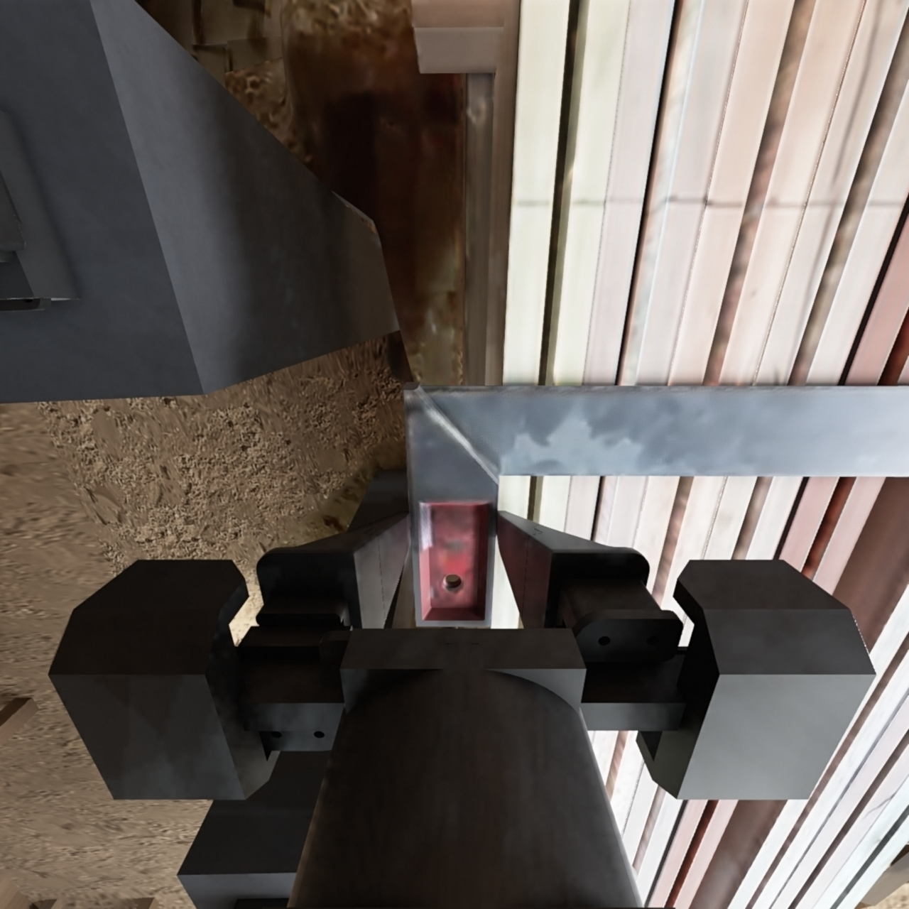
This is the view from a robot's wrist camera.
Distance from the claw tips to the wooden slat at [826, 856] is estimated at 17 in.
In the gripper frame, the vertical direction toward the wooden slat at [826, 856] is down.
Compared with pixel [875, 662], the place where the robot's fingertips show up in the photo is higher.
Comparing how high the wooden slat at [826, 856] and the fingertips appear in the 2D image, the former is lower.
